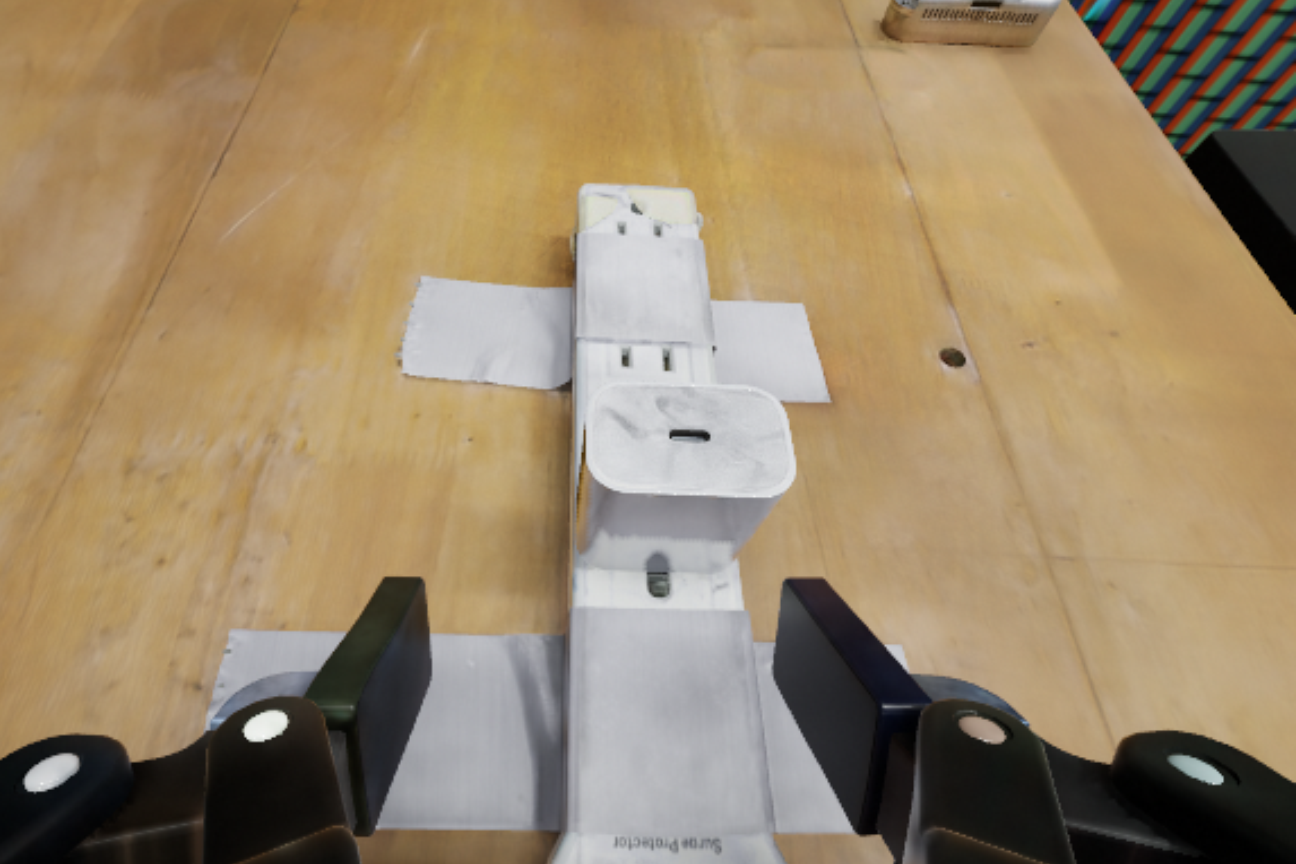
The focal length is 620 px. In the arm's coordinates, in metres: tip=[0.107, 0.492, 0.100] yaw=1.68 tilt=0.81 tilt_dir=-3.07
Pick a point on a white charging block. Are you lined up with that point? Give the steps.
White charging block: pixel (722, 455)
Spot straight below the gripper: (593, 643)
Error right in the picture ~ 0.023 m
Error up in the picture ~ 0.027 m
Picture right, in the arm's axes = (cos(yaw), sin(yaw)) = (cos(1.68), sin(1.68)) = (-0.109, 0.994)
Picture up, in the arm's axes = (-sin(yaw), cos(yaw)) = (-0.994, -0.109)
Move = error right * picture right + error up * picture up = 0.023 * (-0.109, 0.994) + 0.027 * (-0.994, -0.109) = (-0.029, 0.020) m
Goal = tip + move = (0.107, 0.492) + (-0.029, 0.020) = (0.078, 0.512) m
Distance to move = sqrt((-0.029)**2 + 0.020**2) = 0.035 m
Lined up (within 0.02 m)? 0.035 >= 0.02, so no
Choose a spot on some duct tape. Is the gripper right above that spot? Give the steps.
Duct tape: pixel (663, 290)
Spot straight below the gripper: (593, 643)
Error right in the picture ~ 0.025 m
Error up in the picture ~ 0.115 m
Picture right, in the arm's axes = (cos(yaw), sin(yaw)) = (cos(1.68), sin(1.68)) = (-0.109, 0.994)
Picture up, in the arm's axes = (-sin(yaw), cos(yaw)) = (-0.994, -0.109)
Move = error right * picture right + error up * picture up = 0.025 * (-0.109, 0.994) + 0.115 * (-0.994, -0.109) = (-0.117, 0.012) m
Goal = tip + move = (0.107, 0.492) + (-0.117, 0.012) = (-0.010, 0.504) m
Distance to move = sqrt((-0.117)**2 + 0.012**2) = 0.118 m
Lined up (within 0.02 m)? 0.118 >= 0.02, so no
